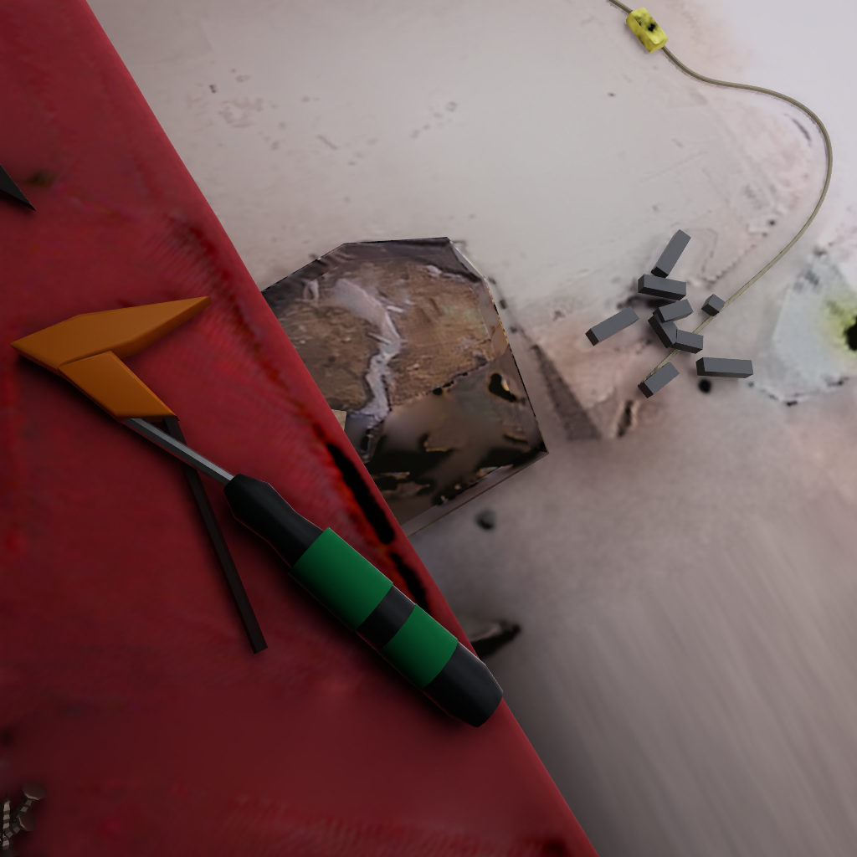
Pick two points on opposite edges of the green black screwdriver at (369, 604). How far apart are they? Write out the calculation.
True size ≈ 15.4 cm
Edge pixels: (194, 450), (492, 712)
Apparent size = √((492 − 194)² + (712 − 450)²) = 397 px
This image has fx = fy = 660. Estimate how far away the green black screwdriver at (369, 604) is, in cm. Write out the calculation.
Depth = focal length × true size ÷ apparent size = 660 × 15.4 ÷ 397 = 25.6 cm
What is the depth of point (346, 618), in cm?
25.3
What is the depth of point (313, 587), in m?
0.25
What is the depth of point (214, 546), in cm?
26.1
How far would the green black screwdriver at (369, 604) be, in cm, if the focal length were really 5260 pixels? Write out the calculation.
Depth = focal length × true size ÷ apparent size = 5260 × 15.4 ÷ 397 = 204.0 cm
